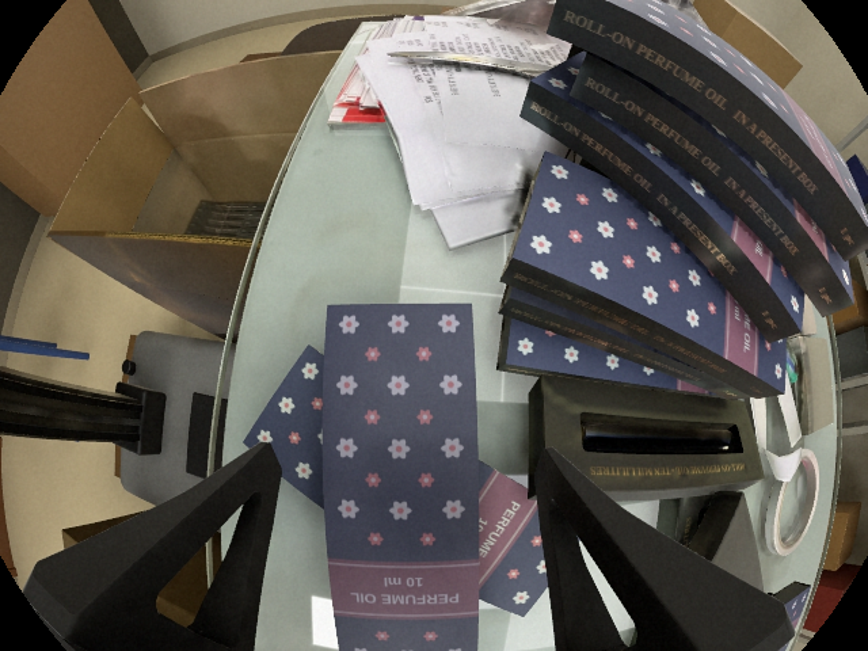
[request] How far forward, along the gripper's axis, is point (179, 261) from the tips of the jaws?
[reply] 24.1 cm.
[request] quick check: the white paper at (459, 228) left or right of the tool tip
[reply] Right.
[request] Which direction along the image's vertical axis must the gripper shift to point at the white paper at (459, 228)?
[reply] Up.
[request] Camera distance of point (686, 144)?
[reply] 8.9 cm.
[request] Q: in the end effector's frame, how should the end effector translate to align with point (686, 144)?
[reply] Right 10.4 cm, then up 9.7 cm.
[request] Point (676, 240) left of the gripper?
[reply] No.
[request] Which direction, left or right, aligns the end effector with point (179, 261)?
[reply] Left.
[request] Approach-axis distance from fingertips to the white paper at (459, 228), please.
[reply] 14.0 cm.
